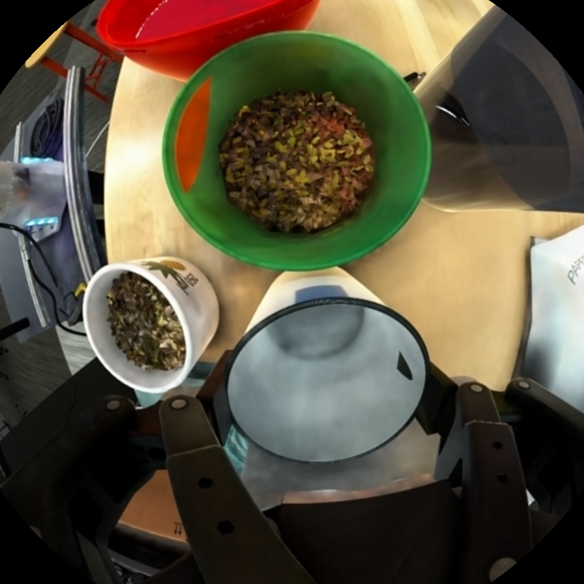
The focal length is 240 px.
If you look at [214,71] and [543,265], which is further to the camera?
[543,265]

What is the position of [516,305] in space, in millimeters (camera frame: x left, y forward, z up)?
(-218, 164, -13)

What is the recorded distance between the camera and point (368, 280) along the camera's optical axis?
0.162 metres

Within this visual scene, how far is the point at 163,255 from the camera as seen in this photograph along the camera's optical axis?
159 mm

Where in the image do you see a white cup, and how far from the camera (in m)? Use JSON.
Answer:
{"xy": [284, 387], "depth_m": 0.129}

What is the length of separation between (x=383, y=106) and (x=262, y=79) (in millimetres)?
67

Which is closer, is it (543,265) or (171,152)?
(171,152)

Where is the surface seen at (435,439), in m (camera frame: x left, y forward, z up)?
(-0.073, 0.093, -0.075)

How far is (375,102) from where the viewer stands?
0.095 m

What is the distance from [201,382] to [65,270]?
49.0cm

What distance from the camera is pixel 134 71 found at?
118 millimetres

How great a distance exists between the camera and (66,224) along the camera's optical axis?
1.118 feet

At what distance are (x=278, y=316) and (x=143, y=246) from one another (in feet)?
0.483

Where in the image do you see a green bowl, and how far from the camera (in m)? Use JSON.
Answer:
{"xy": [185, 150], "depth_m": 0.096}

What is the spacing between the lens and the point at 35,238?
326mm

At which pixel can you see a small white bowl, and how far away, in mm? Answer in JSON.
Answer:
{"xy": [192, 312], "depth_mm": 121}

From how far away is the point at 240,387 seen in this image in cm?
9.2

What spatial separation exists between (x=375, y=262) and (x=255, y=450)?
135 millimetres

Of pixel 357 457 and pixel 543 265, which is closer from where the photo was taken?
pixel 357 457

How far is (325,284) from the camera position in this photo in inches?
3.45
